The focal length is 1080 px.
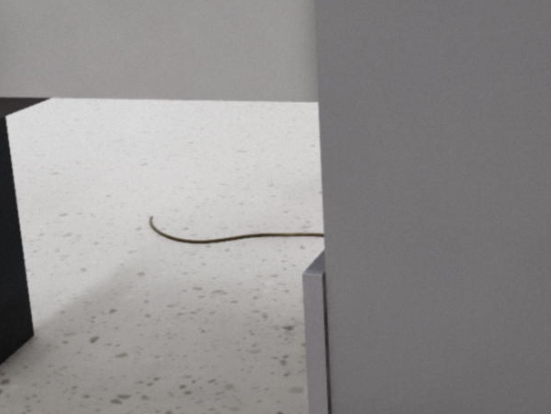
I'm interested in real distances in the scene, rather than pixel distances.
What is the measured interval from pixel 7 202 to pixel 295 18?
1.964 ft

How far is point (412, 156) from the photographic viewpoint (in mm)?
869

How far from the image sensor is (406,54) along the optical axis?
0.85 meters

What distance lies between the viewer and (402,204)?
0.88 m

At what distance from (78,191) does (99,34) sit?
1.17m

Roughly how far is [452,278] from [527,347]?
83 millimetres

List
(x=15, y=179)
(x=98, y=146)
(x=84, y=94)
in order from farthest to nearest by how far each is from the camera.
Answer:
(x=98, y=146) > (x=15, y=179) > (x=84, y=94)

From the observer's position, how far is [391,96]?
860mm

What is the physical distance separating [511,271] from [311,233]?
35.86 inches

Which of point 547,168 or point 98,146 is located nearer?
point 547,168

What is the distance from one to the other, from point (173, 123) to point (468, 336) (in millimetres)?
1834

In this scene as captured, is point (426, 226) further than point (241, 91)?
No

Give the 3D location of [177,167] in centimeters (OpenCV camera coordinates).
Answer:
(-20.4, -8.2, 224.9)

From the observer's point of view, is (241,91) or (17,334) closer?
(241,91)

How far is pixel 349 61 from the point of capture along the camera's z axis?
86.3cm

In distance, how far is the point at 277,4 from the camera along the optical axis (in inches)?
35.60

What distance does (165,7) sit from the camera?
93.9cm

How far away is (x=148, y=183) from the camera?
213.9cm

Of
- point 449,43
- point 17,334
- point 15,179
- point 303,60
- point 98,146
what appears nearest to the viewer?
point 449,43

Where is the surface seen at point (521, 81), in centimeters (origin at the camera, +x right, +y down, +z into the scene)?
(18.7, -9.5, 82.1)

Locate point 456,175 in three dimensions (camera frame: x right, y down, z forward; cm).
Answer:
(14.4, -2.5, 86.1)

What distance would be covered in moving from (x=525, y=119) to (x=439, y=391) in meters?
0.25

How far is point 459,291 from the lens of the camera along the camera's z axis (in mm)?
889
